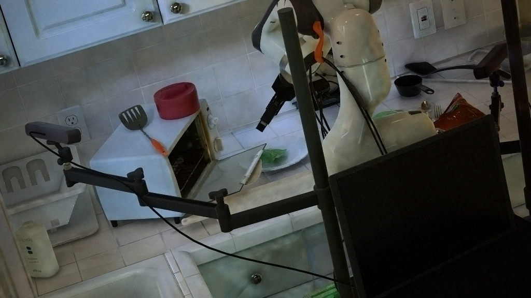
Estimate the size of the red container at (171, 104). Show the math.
Actual span ≈ 11.8 cm
Edge pixels: (156, 107), (198, 95)
Span in pixels = sqrt((198 - 156)^2 + (107 - 95)^2) = 44 px
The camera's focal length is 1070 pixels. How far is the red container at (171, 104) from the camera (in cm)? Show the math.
Depth = focal length * actual span / span in pixels = 1070 * 11.8 / 44 = 287.0 cm
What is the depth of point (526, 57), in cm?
315.8
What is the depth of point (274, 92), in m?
3.261
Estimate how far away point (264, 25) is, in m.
2.632
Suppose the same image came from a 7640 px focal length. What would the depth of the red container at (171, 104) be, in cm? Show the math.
Depth = focal length * actual span / span in pixels = 7640 * 11.8 / 44 = 2048.9 cm
